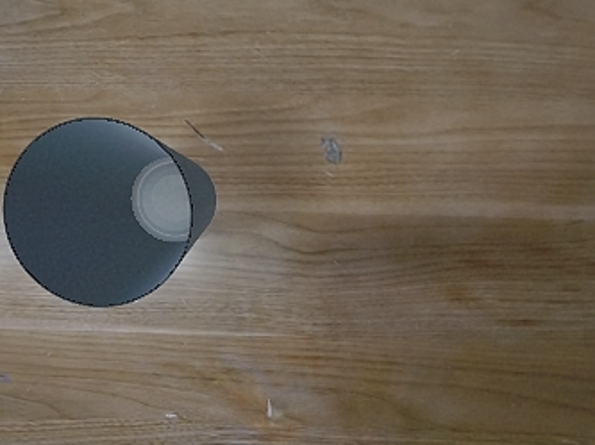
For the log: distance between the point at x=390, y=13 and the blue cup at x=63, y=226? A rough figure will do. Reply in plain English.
The point at x=390, y=13 and the blue cup at x=63, y=226 are 29 centimetres apart.

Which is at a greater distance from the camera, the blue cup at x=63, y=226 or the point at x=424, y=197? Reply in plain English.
For the blue cup at x=63, y=226 versus the point at x=424, y=197, the deeper object is the point at x=424, y=197.

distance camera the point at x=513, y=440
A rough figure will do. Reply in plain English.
The distance from the camera to the point at x=513, y=440 is 42 centimetres.

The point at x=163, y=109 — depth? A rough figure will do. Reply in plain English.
The picture puts the point at x=163, y=109 at a depth of 38 centimetres.

